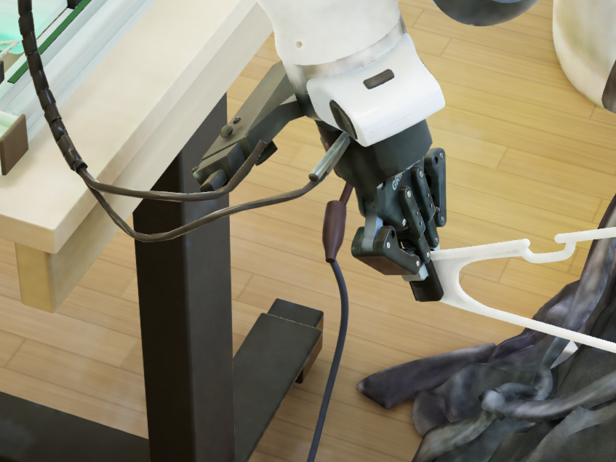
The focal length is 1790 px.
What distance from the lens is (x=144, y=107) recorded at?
1.421m

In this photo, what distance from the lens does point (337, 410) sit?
7.118 ft

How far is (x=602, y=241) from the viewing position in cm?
202.8

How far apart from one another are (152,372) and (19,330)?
20.67 inches

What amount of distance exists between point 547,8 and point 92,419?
3.657 ft

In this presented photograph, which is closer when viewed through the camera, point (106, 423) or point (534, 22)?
point (106, 423)

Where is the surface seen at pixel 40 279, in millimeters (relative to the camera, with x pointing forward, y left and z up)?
(1343, 201, -37)

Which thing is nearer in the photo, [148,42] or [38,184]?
[38,184]

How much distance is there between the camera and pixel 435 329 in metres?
2.283

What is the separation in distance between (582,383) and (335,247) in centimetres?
29.5

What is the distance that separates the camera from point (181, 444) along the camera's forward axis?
183.3 cm

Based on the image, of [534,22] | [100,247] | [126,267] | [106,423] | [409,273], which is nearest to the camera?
[409,273]

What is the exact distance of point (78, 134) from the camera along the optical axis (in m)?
1.392

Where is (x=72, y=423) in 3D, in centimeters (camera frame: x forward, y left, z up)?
(201.2, 26.6, -21.6)

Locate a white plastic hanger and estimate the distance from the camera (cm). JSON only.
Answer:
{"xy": [443, 265], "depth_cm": 132.0}

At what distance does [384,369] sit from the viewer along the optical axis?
7.251 feet

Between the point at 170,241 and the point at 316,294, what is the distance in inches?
27.14

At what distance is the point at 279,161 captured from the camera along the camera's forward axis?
2.536m
